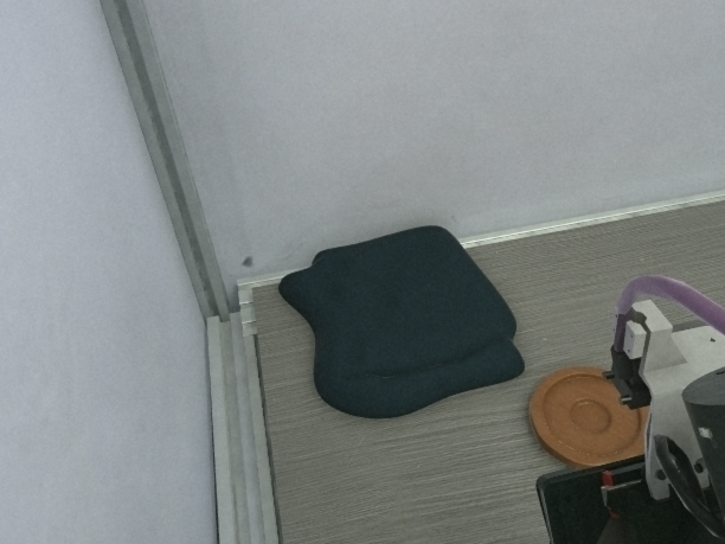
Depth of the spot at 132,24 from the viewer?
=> 23.9 in.
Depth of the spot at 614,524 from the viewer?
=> 13.0 in.
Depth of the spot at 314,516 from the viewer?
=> 23.6 in.
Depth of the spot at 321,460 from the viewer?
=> 25.1 in.
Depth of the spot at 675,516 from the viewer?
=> 12.3 in.
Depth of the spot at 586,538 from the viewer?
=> 12.9 in.
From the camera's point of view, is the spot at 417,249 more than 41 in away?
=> No.
